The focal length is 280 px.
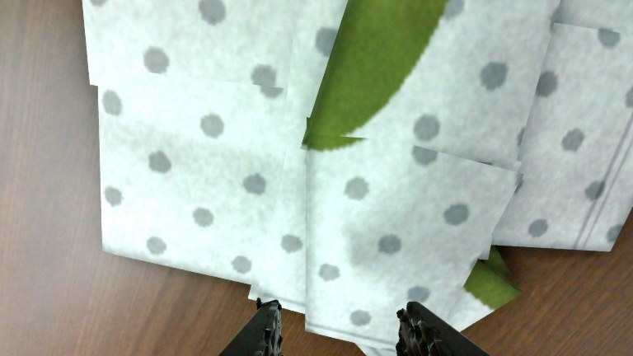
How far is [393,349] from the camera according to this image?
0.123 m

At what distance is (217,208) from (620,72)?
0.497 feet

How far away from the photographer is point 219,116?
0.322 ft

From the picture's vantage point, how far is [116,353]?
5.79 inches

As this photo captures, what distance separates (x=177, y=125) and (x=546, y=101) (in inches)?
5.10

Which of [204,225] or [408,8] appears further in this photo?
[204,225]

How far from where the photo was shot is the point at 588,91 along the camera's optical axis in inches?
3.90

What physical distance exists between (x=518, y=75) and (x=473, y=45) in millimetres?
17

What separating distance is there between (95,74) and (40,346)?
0.481ft

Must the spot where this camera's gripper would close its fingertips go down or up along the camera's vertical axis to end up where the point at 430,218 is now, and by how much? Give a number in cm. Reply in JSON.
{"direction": "up", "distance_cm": 2.6}

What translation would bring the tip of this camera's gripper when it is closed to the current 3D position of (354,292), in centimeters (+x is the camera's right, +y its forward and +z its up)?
(0.8, 3.0, -0.4)

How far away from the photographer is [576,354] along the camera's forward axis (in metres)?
0.149

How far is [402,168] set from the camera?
0.307 feet

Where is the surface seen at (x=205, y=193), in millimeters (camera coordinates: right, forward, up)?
(-42, 107, -6)

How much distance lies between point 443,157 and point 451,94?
0.020 metres

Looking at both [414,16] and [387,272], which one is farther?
[387,272]

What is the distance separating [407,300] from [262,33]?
11.0 centimetres

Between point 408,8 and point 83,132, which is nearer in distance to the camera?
point 408,8

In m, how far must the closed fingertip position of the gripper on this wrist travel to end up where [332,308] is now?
0.036

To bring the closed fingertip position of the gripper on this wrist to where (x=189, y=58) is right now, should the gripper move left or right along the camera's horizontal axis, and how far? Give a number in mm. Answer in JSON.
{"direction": "left", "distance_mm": 49}

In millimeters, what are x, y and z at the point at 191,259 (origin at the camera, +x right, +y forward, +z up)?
(-52, 117, -34)

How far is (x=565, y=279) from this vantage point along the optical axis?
0.439 ft

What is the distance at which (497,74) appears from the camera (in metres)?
0.088

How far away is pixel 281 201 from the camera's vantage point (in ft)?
0.348

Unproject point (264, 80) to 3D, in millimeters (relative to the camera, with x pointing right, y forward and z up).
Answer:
(-18, 95, 33)
